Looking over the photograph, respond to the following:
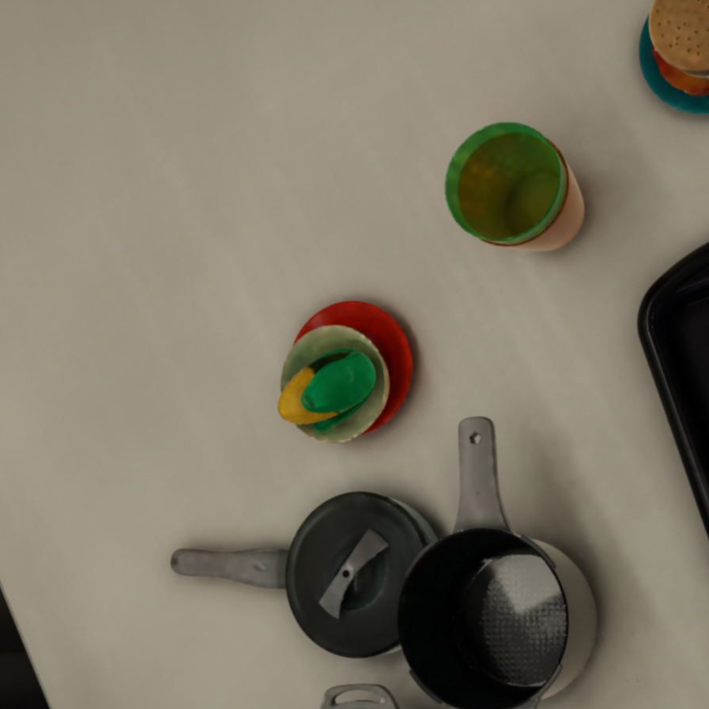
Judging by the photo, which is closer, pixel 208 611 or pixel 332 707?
pixel 332 707

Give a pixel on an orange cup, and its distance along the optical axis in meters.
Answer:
[541,242], 1.047 meters

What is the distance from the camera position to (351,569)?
3.566 ft

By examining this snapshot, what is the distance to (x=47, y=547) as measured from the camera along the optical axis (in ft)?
4.09

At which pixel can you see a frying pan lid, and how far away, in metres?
(356, 578), 1.111 metres

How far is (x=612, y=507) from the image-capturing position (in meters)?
1.06

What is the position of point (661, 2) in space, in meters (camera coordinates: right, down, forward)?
(0.197, -0.226, 1.035)

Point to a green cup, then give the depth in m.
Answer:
(506, 181), 1.096 m

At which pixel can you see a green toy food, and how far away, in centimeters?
(331, 388), 109.8 centimeters

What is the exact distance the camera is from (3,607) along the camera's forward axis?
6.542ft

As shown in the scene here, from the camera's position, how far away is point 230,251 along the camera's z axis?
121.6 centimetres

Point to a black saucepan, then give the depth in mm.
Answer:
(462, 595), 1096 mm

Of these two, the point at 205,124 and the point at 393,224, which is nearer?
the point at 393,224

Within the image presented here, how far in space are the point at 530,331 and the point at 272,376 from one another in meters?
0.20

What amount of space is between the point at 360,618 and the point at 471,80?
389 mm

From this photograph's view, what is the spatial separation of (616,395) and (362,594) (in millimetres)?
220

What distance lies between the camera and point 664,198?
3.541ft

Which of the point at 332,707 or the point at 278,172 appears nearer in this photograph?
the point at 332,707

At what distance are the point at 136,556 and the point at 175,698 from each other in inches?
4.33

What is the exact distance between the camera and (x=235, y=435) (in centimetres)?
119.1

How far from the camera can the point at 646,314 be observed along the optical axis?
1040mm

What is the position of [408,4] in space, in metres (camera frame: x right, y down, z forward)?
(0.040, -0.258, 1.182)
